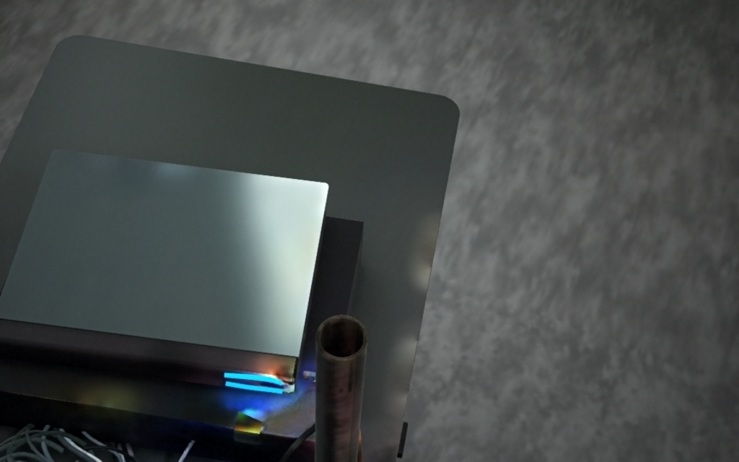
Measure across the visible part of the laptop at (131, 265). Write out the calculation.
True span ≈ 34.3 cm
Edges: (16, 251), (313, 289)
Apparent span = √((313 − 16)² + (289 − 251)²) = 299 px
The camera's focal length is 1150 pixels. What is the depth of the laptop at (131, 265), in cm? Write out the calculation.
Depth = focal length × true span ÷ apparent span = 1150 × 34.3 ÷ 299 = 131.9 cm
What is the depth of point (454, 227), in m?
2.69
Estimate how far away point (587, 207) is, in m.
2.74
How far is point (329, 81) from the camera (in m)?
1.67
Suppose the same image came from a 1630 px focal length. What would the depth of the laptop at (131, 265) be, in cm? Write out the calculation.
Depth = focal length × true span ÷ apparent span = 1630 × 34.3 ÷ 299 = 187.0 cm
